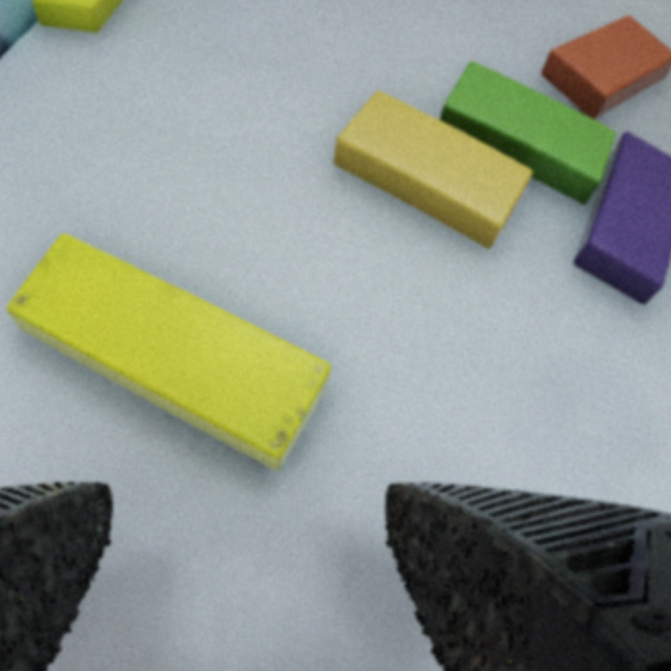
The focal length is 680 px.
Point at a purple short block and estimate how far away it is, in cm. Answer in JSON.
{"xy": [614, 232], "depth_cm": 19.7}
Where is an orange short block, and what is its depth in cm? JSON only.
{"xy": [591, 79], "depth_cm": 22.1}
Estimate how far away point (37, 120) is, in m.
0.23
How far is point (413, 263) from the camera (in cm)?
21.0
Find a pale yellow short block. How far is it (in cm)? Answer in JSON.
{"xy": [397, 144], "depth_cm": 20.8}
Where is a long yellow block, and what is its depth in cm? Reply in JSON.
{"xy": [93, 306], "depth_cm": 18.8}
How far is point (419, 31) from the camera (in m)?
0.25
